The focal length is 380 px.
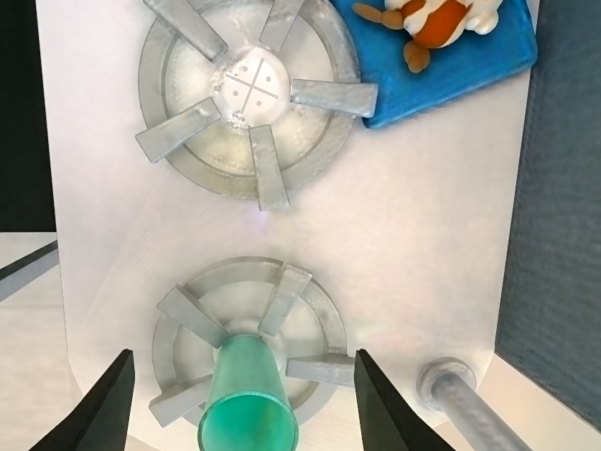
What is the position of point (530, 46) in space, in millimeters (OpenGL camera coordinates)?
(134, 106, -243)

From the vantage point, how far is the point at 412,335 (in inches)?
11.04

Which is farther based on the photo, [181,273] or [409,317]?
[409,317]

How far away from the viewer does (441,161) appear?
0.258 meters

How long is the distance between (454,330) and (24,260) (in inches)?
23.44

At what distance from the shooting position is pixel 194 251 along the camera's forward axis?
0.794ft

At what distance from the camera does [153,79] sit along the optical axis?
20.7 centimetres

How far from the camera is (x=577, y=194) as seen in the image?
0.228 meters

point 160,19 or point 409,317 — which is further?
point 409,317

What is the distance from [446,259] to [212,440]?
185 millimetres

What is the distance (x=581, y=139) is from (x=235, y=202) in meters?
0.194

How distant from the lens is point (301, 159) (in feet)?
0.763

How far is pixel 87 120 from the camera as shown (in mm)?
214

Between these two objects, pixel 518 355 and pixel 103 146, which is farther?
pixel 518 355

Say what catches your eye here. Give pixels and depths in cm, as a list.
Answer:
- green cup [247,398]: 23.5 cm

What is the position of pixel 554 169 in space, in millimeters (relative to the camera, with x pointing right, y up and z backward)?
(145, 33, -242)

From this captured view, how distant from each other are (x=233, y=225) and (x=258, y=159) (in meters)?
0.052

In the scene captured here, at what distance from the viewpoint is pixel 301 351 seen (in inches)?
10.51
